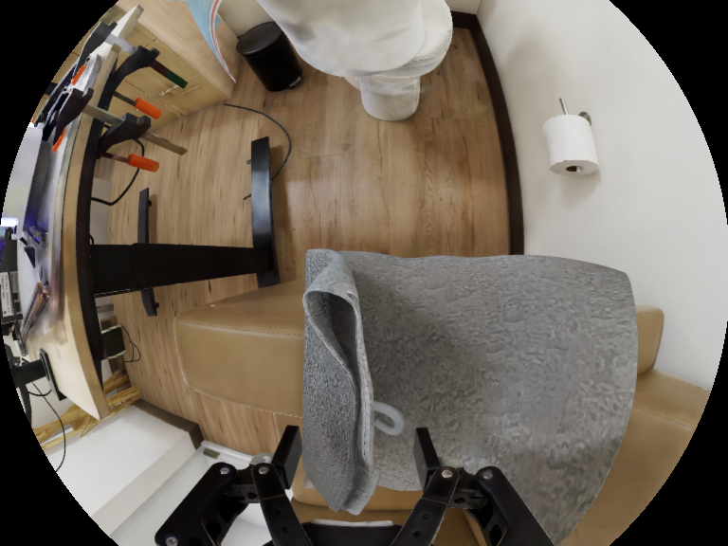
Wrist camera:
Of the blue striped towel @ (211, 31) and the spot at pixel (511, 172), the lower depth value goes to the blue striped towel @ (211, 31).
Seen from the camera, the black pedal bin @ (258, 51) lies at a depth of 62.1 cm.
In terms of distance to the camera, between the spot at pixel (532, 229) and the toilet paper roll @ (568, 145) the larger belongs to the spot at pixel (532, 229).
The depth gap between the spot at pixel (318, 13) and the farther spot at pixel (510, 202) is 55.6 cm.
Of the spot at pixel (429, 57) and the spot at pixel (429, 100), the one nearer the lens is the spot at pixel (429, 57).
In this image, the depth of the spot at pixel (605, 157) is roughly 32.0 cm.
